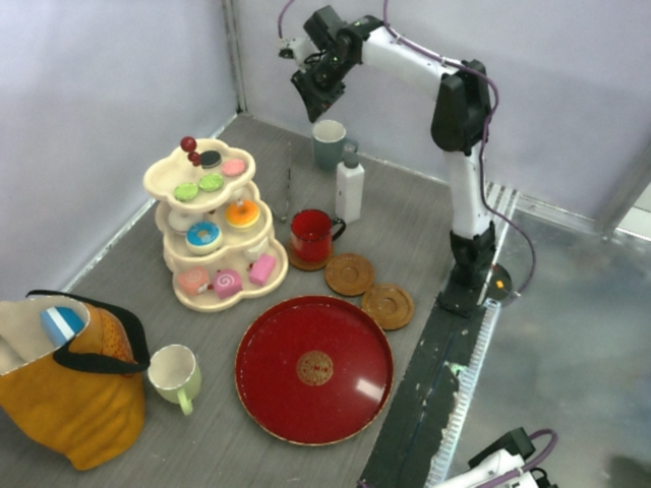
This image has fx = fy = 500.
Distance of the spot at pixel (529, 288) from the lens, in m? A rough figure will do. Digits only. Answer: 1.09
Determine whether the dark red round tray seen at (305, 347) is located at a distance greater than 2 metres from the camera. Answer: nope
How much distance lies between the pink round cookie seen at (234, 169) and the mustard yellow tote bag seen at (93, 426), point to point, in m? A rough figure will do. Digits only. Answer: 0.50
